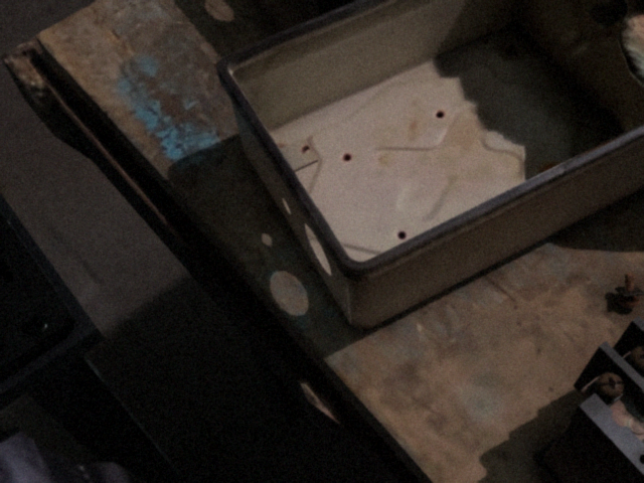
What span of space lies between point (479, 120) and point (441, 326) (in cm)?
12.2

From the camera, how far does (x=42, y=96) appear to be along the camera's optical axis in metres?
0.46

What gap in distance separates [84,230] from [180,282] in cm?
19.1

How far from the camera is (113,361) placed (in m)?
1.08

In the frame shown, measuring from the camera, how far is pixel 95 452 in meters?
0.63

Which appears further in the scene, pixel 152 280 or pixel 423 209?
pixel 152 280

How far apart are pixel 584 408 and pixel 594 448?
0.02m

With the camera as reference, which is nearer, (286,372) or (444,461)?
(444,461)

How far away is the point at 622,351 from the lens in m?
0.28

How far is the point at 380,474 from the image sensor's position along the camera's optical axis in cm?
35.5

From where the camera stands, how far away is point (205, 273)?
15.39 inches

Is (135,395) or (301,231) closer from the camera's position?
(301,231)

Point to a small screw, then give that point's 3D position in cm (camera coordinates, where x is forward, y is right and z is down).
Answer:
[629, 292], at (33.9, 13.8, 2.3)

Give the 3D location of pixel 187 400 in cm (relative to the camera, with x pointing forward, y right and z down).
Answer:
(104.6, -18.6, 22.1)

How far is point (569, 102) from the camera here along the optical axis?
1.334 feet

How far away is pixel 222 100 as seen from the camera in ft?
1.39

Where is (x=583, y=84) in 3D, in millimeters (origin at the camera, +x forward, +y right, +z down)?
(406, 140, -85)

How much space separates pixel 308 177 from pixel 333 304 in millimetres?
73
